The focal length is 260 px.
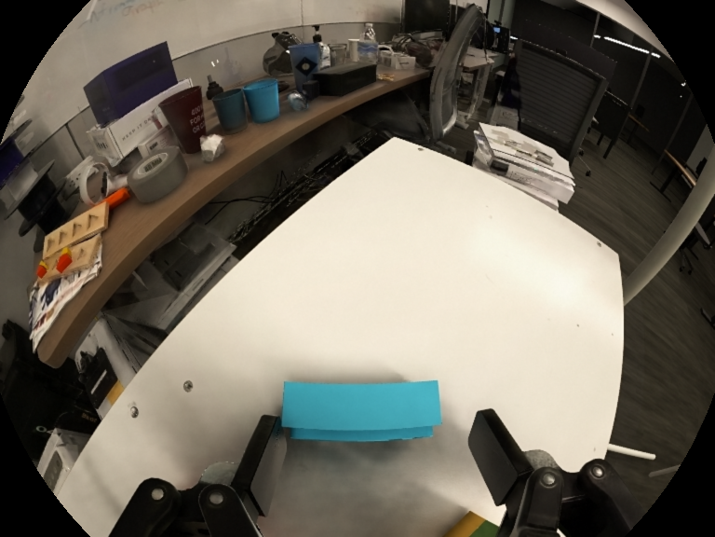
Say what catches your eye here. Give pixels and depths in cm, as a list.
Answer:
- black box (331,85): 55.4 cm
- filament reel (68,206): 36.8 cm
- blue toy block (358,421): 8.9 cm
- purple box (124,89): 25.6 cm
- yellow toy brick (473,524): 7.0 cm
- printed packet (66,290): 22.8 cm

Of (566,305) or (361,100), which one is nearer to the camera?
(566,305)

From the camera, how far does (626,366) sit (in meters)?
0.825

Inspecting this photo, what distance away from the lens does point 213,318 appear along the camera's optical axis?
14.6 cm

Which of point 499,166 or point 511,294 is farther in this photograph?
point 499,166

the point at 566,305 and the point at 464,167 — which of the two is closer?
the point at 566,305

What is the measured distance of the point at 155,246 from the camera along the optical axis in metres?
0.314

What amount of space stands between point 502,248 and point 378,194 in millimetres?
111

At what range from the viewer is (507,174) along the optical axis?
0.617 metres

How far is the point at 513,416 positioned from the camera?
0.112 meters

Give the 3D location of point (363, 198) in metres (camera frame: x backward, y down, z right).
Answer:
(-0.210, -0.058, 0.005)

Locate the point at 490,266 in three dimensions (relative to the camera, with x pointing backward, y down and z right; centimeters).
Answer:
(-17.2, -0.2, 9.6)

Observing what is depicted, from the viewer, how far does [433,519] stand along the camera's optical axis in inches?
3.25

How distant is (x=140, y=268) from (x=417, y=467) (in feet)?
3.303

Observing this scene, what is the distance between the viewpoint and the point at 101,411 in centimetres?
39.7

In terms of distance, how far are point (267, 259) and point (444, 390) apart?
13.9 centimetres

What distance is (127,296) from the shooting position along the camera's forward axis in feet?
1.776

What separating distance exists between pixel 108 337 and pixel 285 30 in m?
1.415
